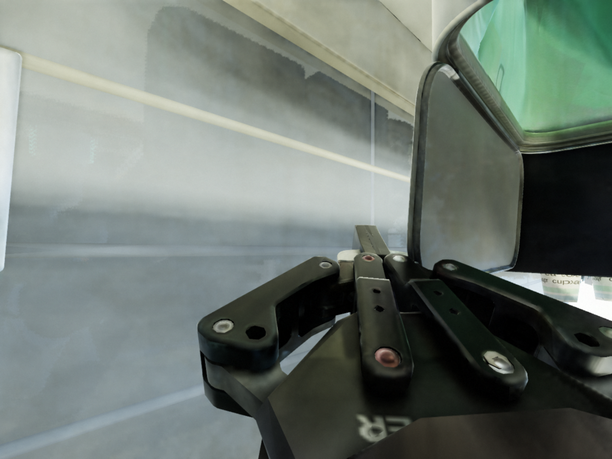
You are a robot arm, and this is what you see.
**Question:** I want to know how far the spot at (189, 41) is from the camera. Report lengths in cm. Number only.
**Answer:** 23.2

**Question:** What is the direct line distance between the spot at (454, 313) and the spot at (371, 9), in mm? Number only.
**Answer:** 404

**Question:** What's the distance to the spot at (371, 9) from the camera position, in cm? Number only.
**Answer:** 37.0

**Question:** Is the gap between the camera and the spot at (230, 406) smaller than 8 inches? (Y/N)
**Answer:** Y

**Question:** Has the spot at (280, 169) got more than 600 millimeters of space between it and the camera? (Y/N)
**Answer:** N

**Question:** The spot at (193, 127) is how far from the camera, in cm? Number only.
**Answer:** 23.2

